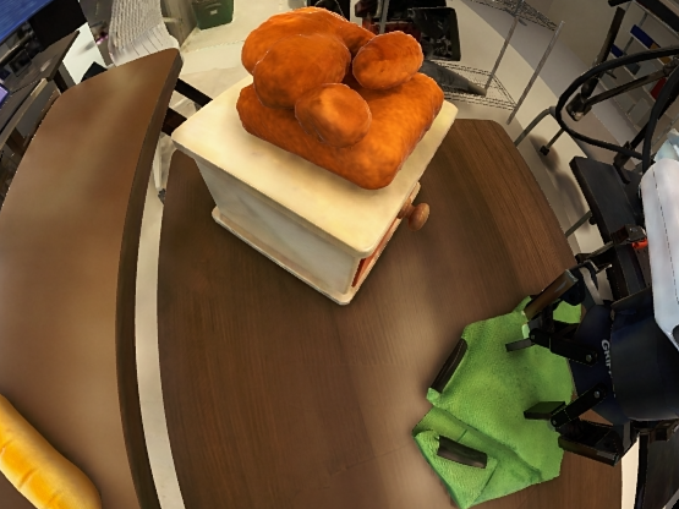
From the camera, how far is the orange plush toy near (362,115)? Measure in cm. -> Approximately 11.0 cm.
Distance of pixel (476,211) from the lens? Measure in cm. -> Roughly 28.8 cm.
If you measured from the camera, would pixel (598,176) or pixel (151,186) be closer? -> Pixel (598,176) is closer.
